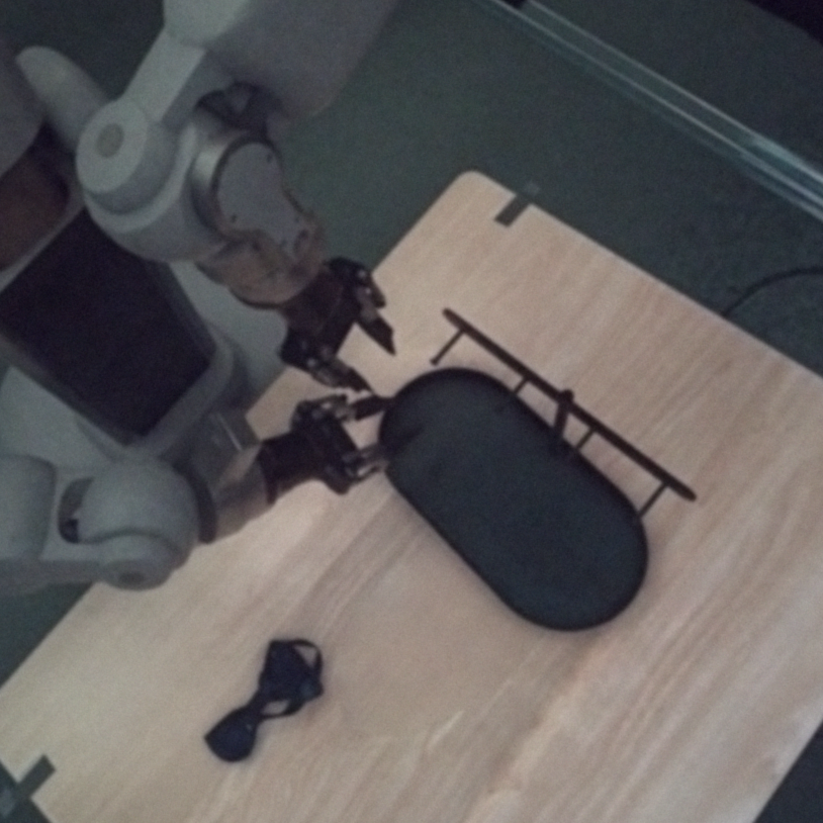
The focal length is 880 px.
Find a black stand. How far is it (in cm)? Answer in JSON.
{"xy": [574, 568], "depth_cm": 83.9}
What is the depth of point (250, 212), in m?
0.478
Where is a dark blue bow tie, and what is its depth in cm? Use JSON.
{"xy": [280, 676], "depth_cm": 83.7}
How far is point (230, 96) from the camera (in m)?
0.471
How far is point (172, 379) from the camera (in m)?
1.250
